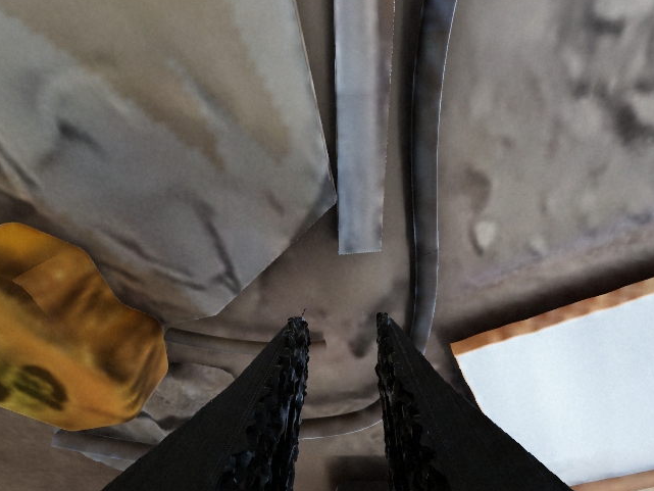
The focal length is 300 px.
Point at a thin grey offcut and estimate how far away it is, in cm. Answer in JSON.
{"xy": [358, 199], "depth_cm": 11.6}
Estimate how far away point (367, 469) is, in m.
0.220
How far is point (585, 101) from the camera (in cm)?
10.9
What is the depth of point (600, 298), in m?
0.131
